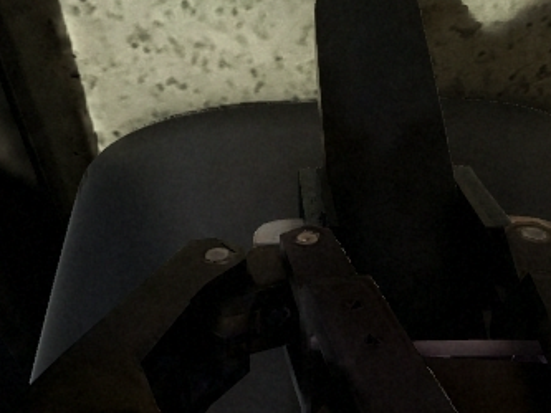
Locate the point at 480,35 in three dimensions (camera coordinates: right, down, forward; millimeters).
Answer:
(80, -67, 233)

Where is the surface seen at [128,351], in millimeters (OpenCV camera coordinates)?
(-22, 21, 94)

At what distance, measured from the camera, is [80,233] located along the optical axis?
24.5cm

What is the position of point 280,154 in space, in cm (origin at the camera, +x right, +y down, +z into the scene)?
(0.2, -2.1, 23.5)

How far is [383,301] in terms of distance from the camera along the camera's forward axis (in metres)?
0.10

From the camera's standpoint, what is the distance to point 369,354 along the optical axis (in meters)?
0.09

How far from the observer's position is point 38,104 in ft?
0.85

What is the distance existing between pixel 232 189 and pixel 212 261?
110 millimetres

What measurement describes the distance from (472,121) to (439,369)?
0.561ft

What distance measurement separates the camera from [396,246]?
142 millimetres

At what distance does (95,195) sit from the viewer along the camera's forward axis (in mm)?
253

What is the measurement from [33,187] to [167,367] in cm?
18.7

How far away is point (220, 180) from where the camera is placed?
0.23 meters

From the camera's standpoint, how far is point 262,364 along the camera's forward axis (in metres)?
0.18

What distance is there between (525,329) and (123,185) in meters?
0.17

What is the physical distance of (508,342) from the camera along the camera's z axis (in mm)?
100

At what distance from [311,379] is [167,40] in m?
0.17

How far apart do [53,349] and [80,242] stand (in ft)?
0.14
